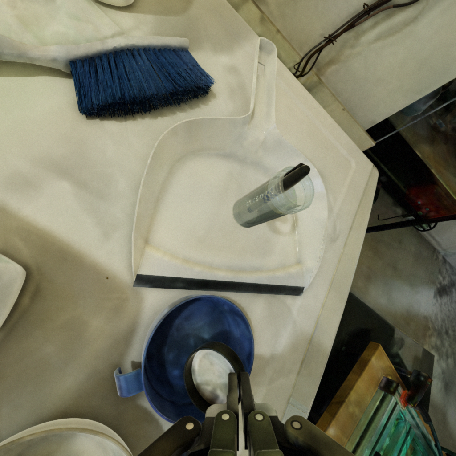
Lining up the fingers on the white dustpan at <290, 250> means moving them 3.3 in to the right and 3.6 in up.
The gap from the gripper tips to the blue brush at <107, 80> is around 12.2 in.
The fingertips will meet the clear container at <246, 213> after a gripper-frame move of 0.6 in to the right, 5.4 in up and 3.6 in forward.
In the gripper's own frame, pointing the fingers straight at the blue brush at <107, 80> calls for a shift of 5.3 in to the left and 10.8 in up.
